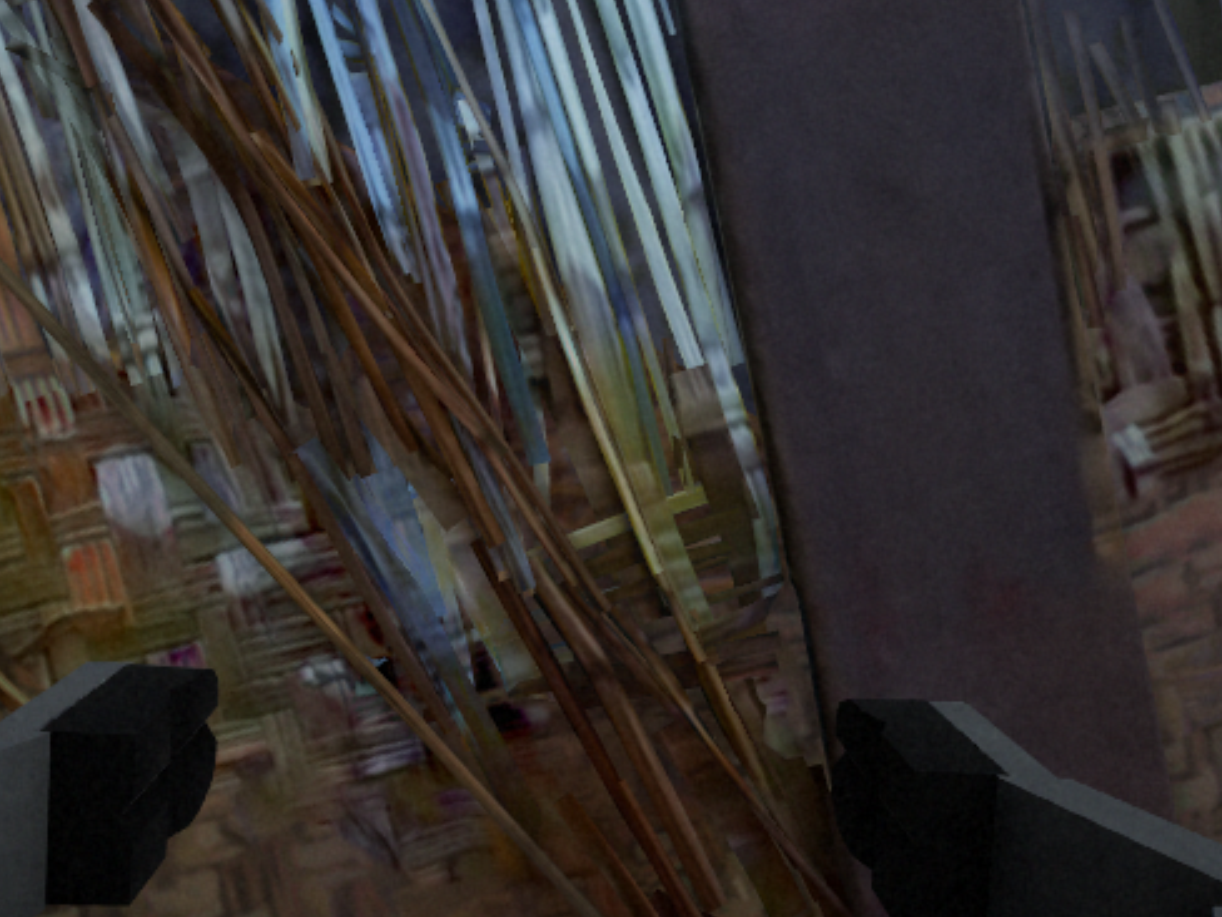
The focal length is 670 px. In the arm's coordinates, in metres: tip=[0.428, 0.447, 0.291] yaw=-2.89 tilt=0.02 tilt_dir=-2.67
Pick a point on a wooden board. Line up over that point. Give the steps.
Wooden board: pixel (847, 254)
Going straight down, the gripper lands at: (530, 442)
Error right in the image ≈ 0.157 m
Error up in the image ≈ 0.105 m
Image right, in the arm's axes = (cos(yaw), sin(yaw)) = (cos(-2.89), sin(-2.89)) = (-0.969, -0.249)
Image up, in the arm's axes = (-sin(yaw), cos(yaw)) = (0.249, -0.969)
Move = error right × image right + error up × image up = 0.157 × (-0.969, -0.249) + 0.105 × (0.249, -0.969) = (-0.126, -0.141) m
Goal = tip + move = (0.428, 0.447) + (-0.126, -0.141) = (0.302, 0.306) m
Length of the move = √((-0.126)² + (-0.141)²) = 0.189 m
Already lined up (within 0.02 m)? 0.189 ≥ 0.02, so no
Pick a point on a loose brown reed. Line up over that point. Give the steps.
Loose brown reed: pixel (409, 352)
Going straight down, the gripper lands at: (530, 442)
Error right in the image ≈ -0.059 m
Error up in the image ≈ 0.045 m
Image right, in the arm's axes = (cos(yaw), sin(yaw)) = (cos(-2.89), sin(-2.89)) = (-0.969, -0.249)
Image up, in the arm's axes = (-sin(yaw), cos(yaw)) = (0.249, -0.969)
Move = error right × image right + error up × image up = -0.059 × (-0.969, -0.249) + 0.045 × (0.249, -0.969) = (0.068, -0.029) m
Goal = tip + move = (0.428, 0.447) + (0.068, -0.029) = (0.496, 0.418) m
Length of the move = √(0.068² + (-0.029)²) = 0.074 m
Already lined up (within 0.02 m)? 0.074 ≥ 0.02, so no
